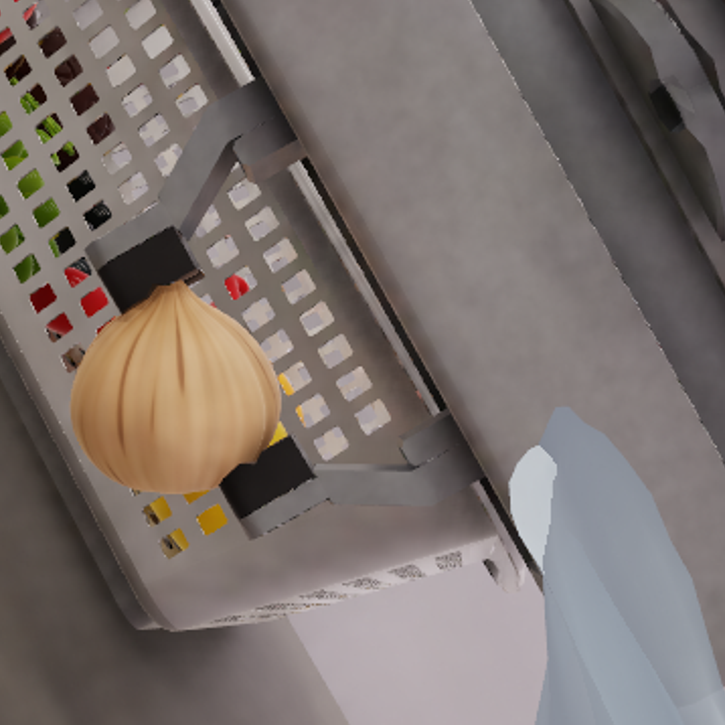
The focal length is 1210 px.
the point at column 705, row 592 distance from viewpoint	22.5 cm
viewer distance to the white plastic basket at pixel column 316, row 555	33.0 cm
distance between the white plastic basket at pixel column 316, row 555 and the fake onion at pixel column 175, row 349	12.0 cm
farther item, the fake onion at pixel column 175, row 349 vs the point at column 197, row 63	the point at column 197, row 63
